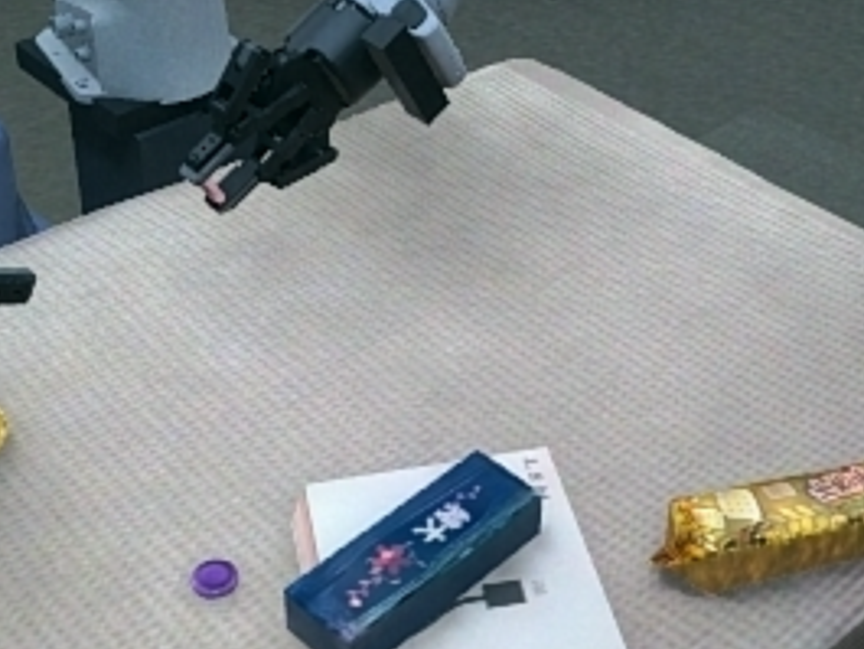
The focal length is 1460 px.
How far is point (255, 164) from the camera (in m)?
1.08
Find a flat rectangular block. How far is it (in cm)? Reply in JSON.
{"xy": [533, 637], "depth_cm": 85.8}
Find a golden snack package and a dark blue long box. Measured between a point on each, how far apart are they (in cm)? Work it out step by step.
Golden snack package: pixel (731, 546), depth ≈ 92.9 cm
Dark blue long box: pixel (409, 575), depth ≈ 85.3 cm
Gap across the image ≈ 20.1 cm
Depth gap = 92.9 - 85.3 = 7.6 cm
Distance = √(gap across the image² + depth gap²) = √(20.1² + 7.6²) = 21.5 cm
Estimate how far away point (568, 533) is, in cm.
93.0
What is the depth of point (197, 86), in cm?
144.8
